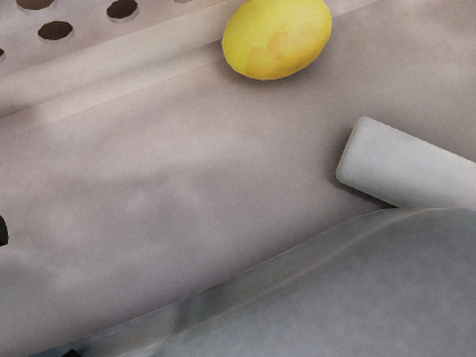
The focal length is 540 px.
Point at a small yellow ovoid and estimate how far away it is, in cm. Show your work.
Position in the image: (294, 24)
Edges: (225, 58), (328, 7)
Span in the image = √((328 − 225)² + (58 − 7)²) = 115 px
Actual span ≈ 2.4 cm
Distance = focal length × actual span ÷ span in the image = 540 × 2.4 ÷ 115 = 11.3 cm
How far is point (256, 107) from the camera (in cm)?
12.4
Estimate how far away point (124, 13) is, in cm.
13.3
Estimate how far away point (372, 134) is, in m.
0.108
